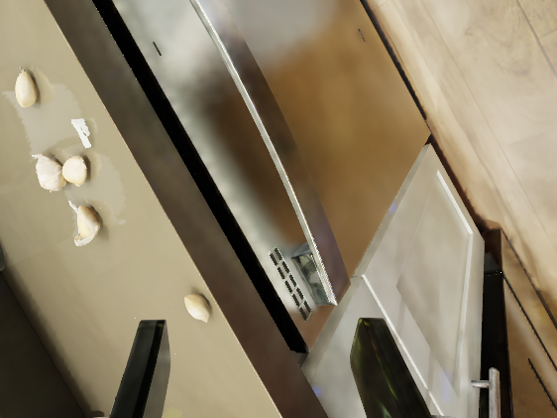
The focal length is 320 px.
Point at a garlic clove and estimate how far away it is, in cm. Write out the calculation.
Pixel: (24, 96)
Edge pixels: (26, 72), (26, 107)
Size in pixels = 107 − 72 = 35 px
Physical size ≈ 2.9 cm
Distance = focal length × physical size ÷ size in pixels = 320 × 2.9 ÷ 35 = 26.5 cm
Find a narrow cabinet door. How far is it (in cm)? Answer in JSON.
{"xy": [443, 328], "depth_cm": 50.7}
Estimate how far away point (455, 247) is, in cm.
68.3
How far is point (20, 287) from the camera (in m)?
0.586
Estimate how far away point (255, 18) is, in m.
0.432
